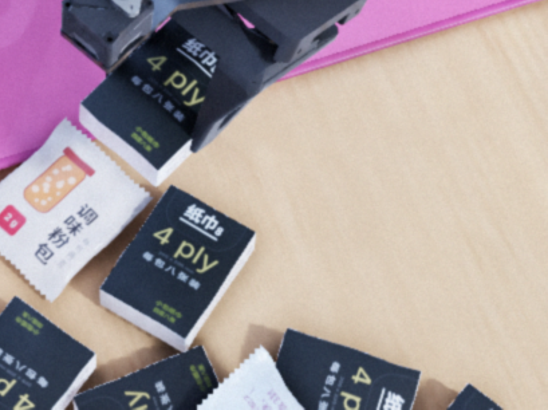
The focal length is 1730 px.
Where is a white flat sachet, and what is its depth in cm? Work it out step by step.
Pixel: (54, 229)
Edge pixels: (6, 259), (106, 156)
Span in pixels = √((106 - 6)² + (259 - 156)²) = 144 px
Real span ≈ 7.0 cm
Depth = focal length × real span / span in pixels = 1730 × 7.0 / 144 = 84.1 cm
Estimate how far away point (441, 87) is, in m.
0.862
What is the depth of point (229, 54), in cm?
68.6
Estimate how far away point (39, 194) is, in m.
0.827
